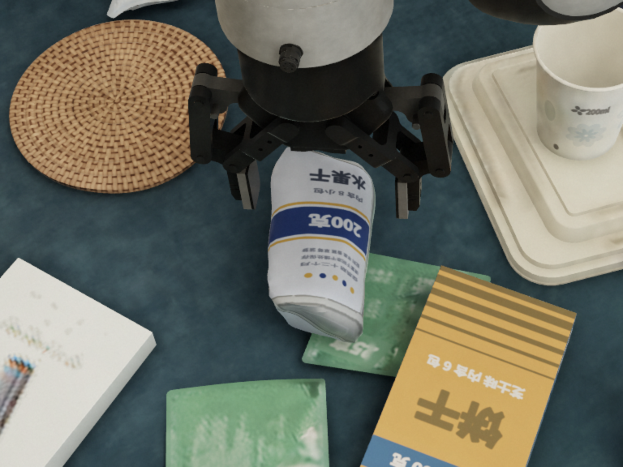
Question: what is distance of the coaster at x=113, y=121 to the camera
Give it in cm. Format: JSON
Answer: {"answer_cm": 89.8}

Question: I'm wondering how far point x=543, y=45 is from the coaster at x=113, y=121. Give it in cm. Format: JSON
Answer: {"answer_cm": 30.6}

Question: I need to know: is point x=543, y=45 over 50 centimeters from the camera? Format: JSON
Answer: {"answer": true}

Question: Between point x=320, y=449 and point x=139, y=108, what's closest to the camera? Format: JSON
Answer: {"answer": "point x=320, y=449"}

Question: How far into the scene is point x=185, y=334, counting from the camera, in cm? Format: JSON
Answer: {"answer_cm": 80.7}

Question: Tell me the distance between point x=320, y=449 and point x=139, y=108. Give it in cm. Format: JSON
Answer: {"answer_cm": 29.4}

